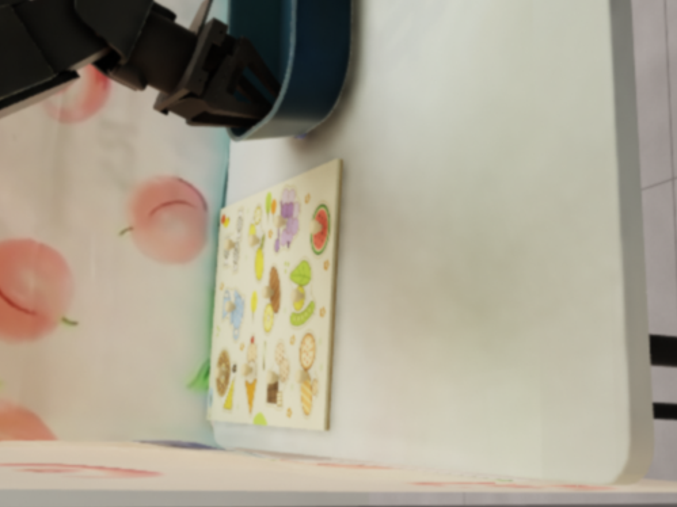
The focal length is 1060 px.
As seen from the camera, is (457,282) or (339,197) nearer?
(457,282)

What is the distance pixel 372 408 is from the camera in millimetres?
779

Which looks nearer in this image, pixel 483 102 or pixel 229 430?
pixel 483 102

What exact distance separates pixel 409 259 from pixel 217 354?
392 millimetres

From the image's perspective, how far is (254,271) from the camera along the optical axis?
1.018 meters

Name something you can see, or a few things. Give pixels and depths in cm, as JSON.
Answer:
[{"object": "wooden puzzle board", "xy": [314, 193], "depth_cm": 90.6}]

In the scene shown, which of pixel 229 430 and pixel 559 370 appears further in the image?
pixel 229 430

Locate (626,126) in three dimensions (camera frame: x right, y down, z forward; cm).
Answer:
(15.5, -6.8, 56.3)

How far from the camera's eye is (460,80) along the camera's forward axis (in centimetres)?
71.3

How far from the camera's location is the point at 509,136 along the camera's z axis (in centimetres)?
65.1

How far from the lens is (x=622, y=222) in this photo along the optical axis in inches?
21.59

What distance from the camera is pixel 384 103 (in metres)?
0.814

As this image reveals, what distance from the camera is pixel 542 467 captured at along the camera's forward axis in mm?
585

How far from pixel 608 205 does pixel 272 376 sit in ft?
1.454

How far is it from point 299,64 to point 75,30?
0.570ft

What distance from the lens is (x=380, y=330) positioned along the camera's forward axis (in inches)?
30.72

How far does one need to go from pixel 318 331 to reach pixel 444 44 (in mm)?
263

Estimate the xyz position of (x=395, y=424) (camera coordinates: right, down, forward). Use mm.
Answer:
(40, 121, 744)
